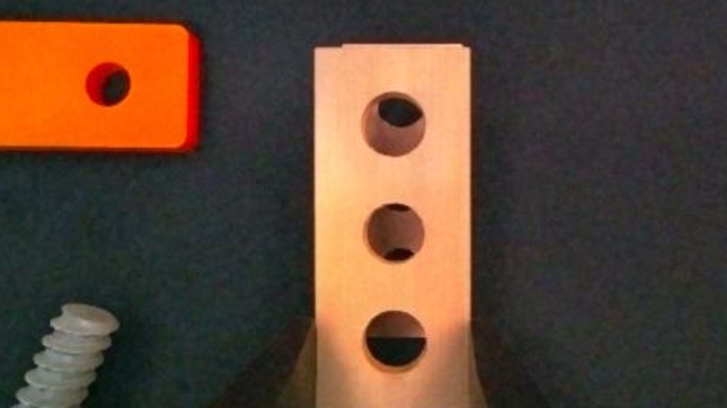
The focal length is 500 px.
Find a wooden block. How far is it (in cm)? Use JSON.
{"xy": [437, 87], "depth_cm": 9.3}
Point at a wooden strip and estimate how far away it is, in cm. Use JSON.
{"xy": [5, 112], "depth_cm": 11.8}
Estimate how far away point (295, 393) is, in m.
0.079
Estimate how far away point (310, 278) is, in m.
0.121
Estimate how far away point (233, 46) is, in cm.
12.6
